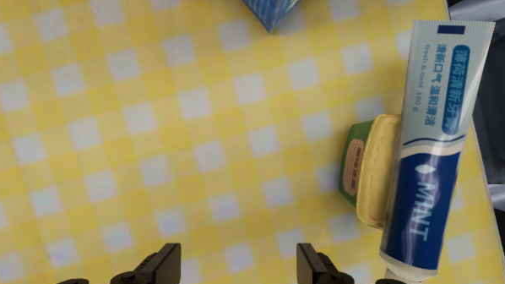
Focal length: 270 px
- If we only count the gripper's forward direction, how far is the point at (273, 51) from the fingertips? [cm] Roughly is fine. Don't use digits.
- eleven centimetres
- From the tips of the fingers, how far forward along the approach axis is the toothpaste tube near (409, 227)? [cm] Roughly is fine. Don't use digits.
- three centimetres
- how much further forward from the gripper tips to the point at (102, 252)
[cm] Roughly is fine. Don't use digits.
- thirteen centimetres
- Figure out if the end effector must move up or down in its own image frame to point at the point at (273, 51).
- up
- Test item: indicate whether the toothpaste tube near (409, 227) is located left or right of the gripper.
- right
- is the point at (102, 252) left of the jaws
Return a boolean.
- true
